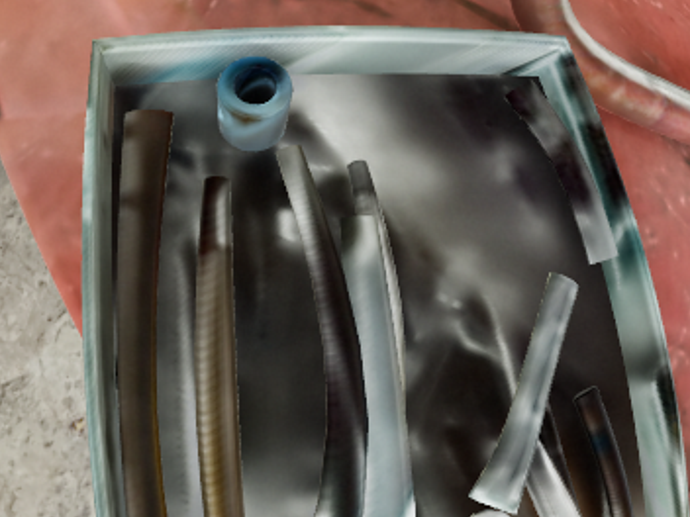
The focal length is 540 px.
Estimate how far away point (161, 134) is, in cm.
12.9
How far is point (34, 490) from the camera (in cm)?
67.8
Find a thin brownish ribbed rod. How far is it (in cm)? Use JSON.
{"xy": [216, 463], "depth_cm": 10.1}
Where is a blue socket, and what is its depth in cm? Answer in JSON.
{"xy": [255, 116], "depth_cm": 12.7}
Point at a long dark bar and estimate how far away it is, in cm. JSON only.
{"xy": [138, 461], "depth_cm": 10.4}
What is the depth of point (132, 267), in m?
0.118
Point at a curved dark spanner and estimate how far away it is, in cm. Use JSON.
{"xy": [342, 357], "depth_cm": 10.7}
